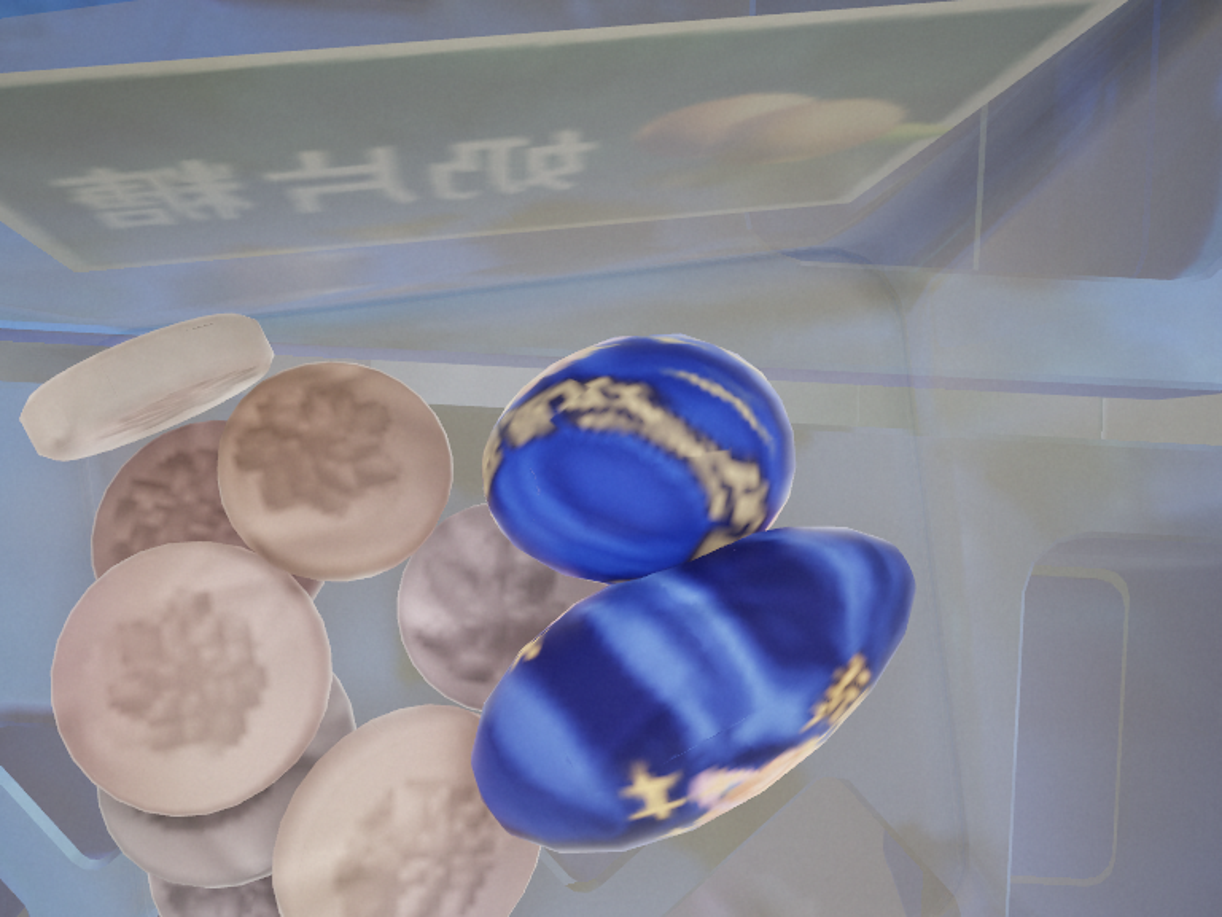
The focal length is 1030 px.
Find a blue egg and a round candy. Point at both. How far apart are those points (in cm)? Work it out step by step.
Blue egg: at (654, 726), depth ≈ 14.7 cm
Round candy: at (136, 381), depth ≈ 16.0 cm
Offset in the image plane ≈ 9.5 cm
Depth offset = 16.0 − 14.7 = 1.3 cm
Straight-line distance = √(offset in the image plane² + depth offset²) = √(9.5² + 1.3²) = 9.6 cm
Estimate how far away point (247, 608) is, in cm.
17.5
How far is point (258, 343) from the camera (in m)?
0.177
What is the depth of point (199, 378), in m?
0.166
